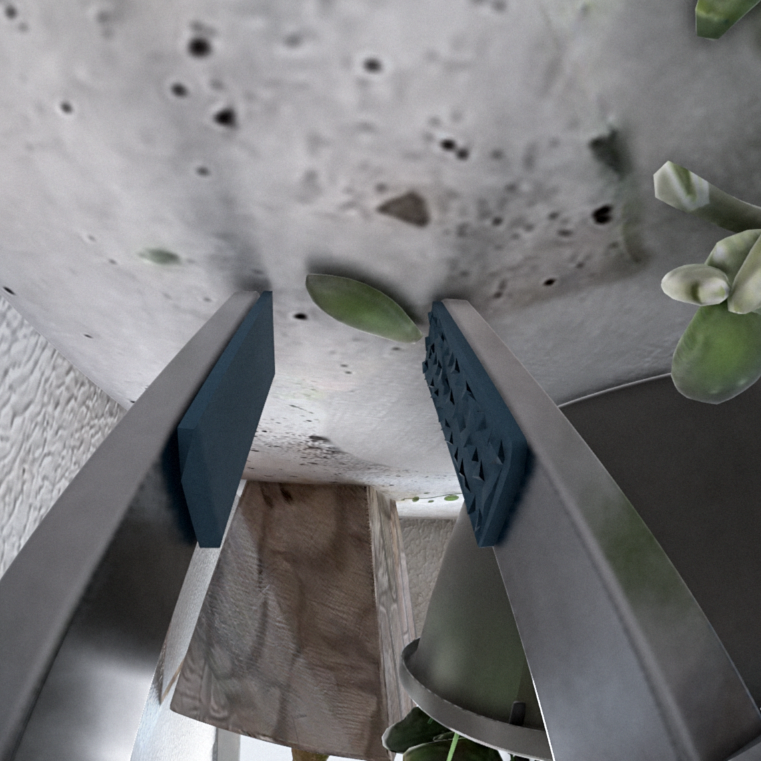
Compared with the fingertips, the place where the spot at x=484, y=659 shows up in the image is lower.
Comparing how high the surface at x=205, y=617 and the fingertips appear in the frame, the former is lower.
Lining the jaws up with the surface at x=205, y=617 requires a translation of 12.6 cm left and 30.6 cm down.
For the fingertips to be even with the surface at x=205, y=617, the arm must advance 9.8 cm.
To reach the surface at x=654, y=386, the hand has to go right.
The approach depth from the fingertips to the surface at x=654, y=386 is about 1.4 cm.
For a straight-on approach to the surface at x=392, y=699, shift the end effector 3.4 cm right and 32.2 cm down.
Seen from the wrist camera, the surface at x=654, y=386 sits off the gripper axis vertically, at 2.4 cm down.
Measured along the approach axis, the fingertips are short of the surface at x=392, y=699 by 3.4 cm.
